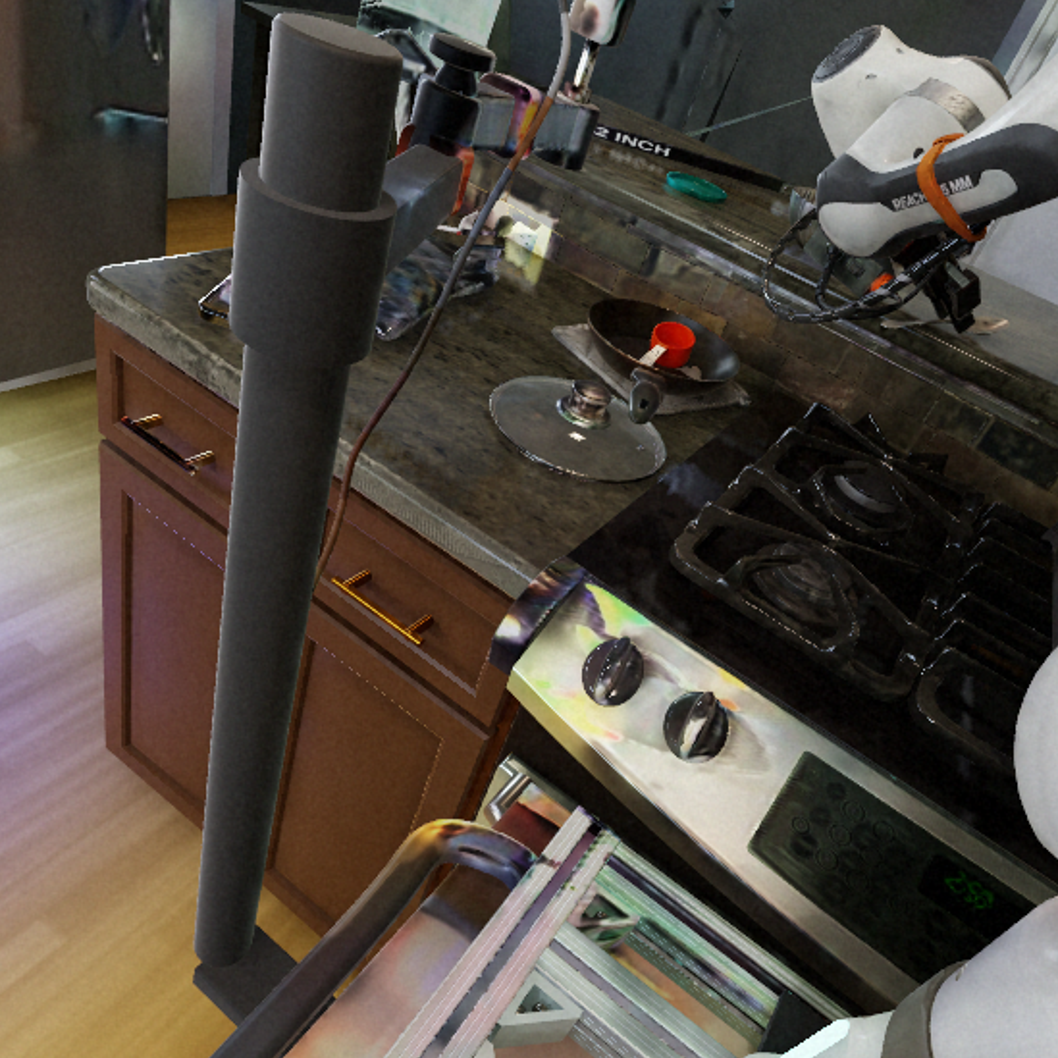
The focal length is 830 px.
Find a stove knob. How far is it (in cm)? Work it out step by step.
Position in the image: (608, 675)
Edge pixels: (612, 639), (612, 707)
Span in the image = 707 - 639 = 68 px
True span ≈ 5.2 cm
Depth = focal length * true span / span in the image = 830 * 5.2 / 68 = 63.5 cm
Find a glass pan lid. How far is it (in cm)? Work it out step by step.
Position in the image: (592, 426)
Edge pixels: (496, 387), (660, 469)
Span in the image = sqrt((660 - 496)^2 + (469 - 387)^2) = 183 px
True span ≈ 19.2 cm
Depth = focal length * true span / span in the image = 830 * 19.2 / 183 = 87.1 cm
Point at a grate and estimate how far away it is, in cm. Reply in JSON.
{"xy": [970, 613], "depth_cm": 75.5}
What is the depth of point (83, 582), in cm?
167.2
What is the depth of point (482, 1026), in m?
0.459
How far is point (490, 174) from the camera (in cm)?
124.6
